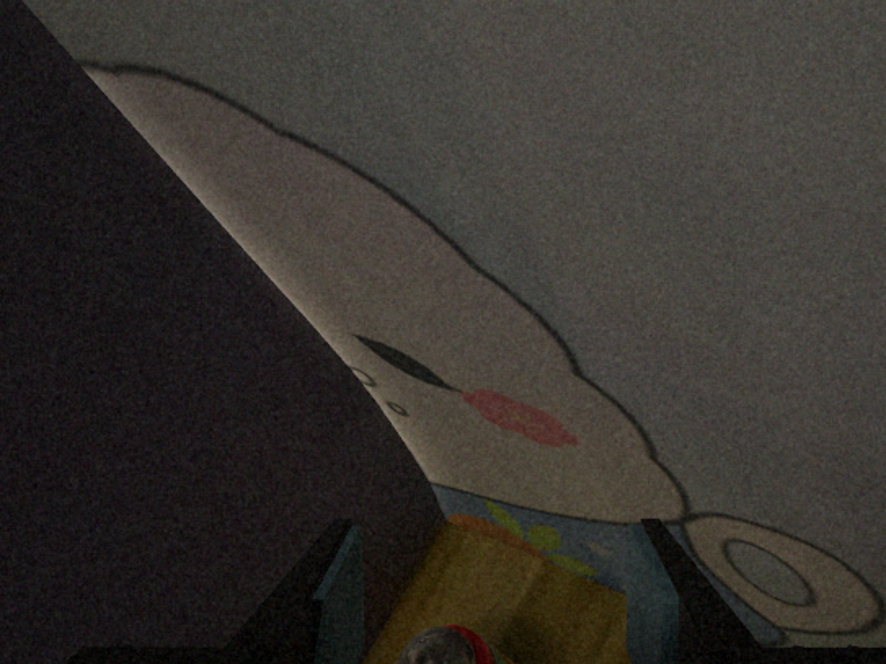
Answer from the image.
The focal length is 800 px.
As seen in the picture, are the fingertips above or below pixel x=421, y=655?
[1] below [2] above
2
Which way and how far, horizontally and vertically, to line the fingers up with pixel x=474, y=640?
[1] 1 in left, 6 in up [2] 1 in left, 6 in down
2
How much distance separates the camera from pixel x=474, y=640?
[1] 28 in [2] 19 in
2
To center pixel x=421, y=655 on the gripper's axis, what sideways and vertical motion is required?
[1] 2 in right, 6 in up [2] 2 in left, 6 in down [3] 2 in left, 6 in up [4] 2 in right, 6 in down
2
